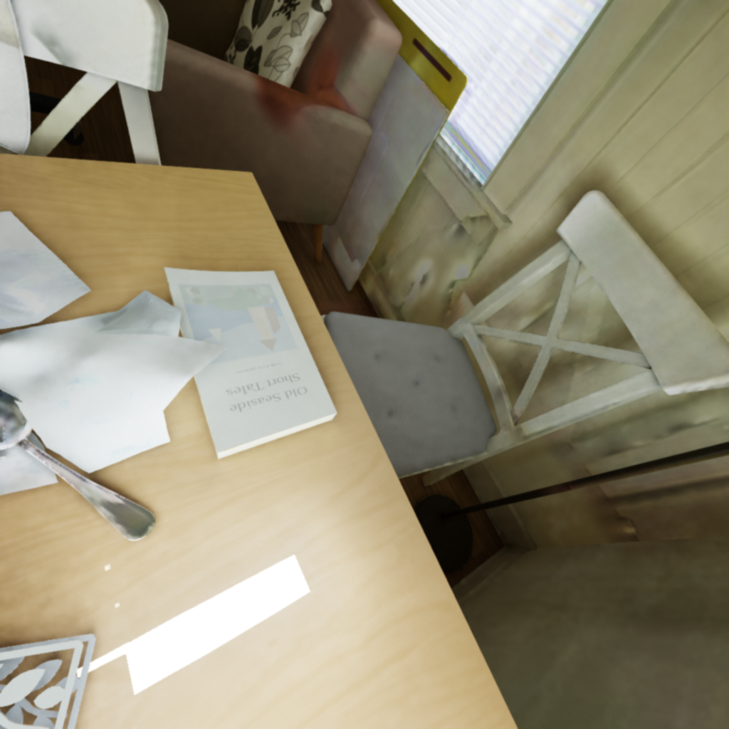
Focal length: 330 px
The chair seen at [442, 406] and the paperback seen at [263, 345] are 52.3 centimetres apart.
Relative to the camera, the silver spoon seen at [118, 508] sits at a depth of 27.3 centimetres.
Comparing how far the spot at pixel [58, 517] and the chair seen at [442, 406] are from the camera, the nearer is the spot at pixel [58, 517].
